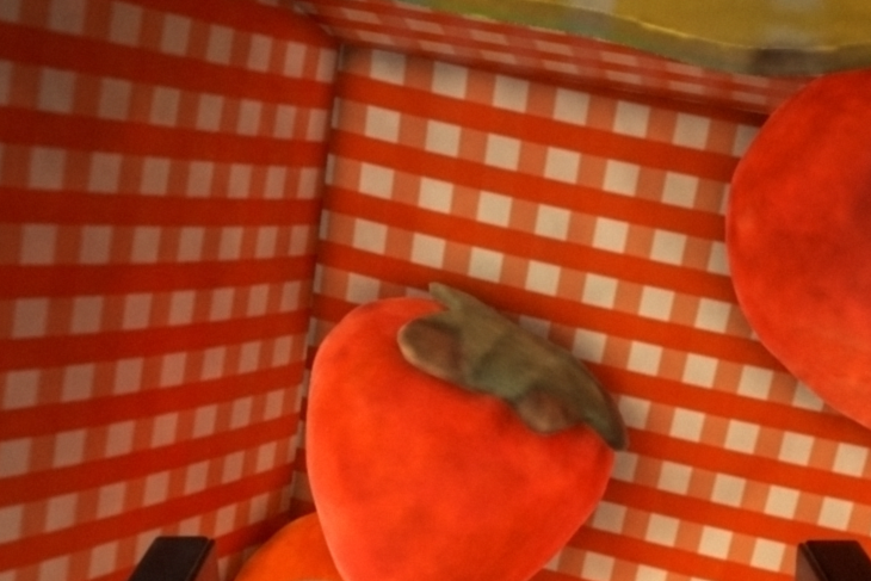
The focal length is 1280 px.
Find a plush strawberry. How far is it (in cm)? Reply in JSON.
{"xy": [403, 443], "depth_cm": 18.8}
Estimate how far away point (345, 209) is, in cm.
24.0
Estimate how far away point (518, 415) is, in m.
0.197
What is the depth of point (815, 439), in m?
0.232
